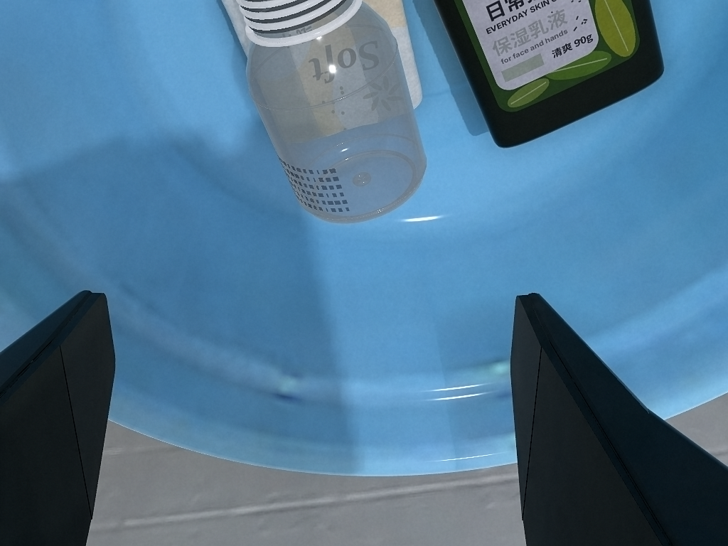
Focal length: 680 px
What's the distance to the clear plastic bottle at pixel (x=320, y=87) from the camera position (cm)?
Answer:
16.9
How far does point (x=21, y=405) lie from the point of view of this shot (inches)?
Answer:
2.7
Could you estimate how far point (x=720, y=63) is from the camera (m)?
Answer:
0.219
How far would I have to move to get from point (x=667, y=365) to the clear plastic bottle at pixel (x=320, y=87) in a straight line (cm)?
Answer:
14.4
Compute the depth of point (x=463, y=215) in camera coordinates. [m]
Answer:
0.268
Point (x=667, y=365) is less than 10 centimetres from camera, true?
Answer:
no
